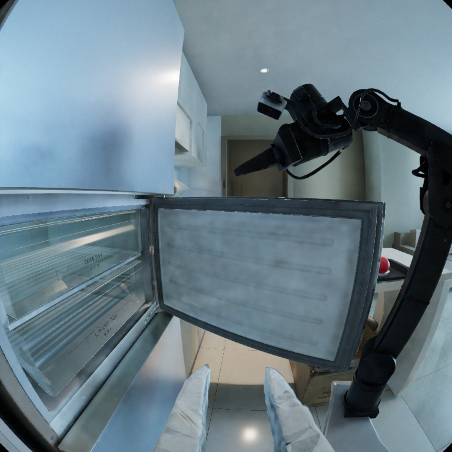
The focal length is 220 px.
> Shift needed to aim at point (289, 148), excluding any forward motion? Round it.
Right by 8 cm; up by 16 cm.
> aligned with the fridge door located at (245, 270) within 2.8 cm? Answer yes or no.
No.
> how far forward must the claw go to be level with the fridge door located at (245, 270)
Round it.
34 cm.
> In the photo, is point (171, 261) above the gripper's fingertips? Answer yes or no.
Yes.
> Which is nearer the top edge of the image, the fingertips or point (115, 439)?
The fingertips.
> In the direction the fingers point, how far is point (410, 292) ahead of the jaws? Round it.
13 cm.
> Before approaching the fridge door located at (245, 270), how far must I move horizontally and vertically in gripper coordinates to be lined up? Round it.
Right by 4 cm; down by 5 cm.
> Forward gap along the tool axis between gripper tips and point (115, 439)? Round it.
8 cm.
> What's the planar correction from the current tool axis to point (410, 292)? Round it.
Right by 28 cm; down by 4 cm.
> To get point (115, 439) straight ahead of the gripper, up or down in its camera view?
Down.
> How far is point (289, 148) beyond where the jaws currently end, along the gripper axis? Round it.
20 cm.
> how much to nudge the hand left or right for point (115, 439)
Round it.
Left by 21 cm.
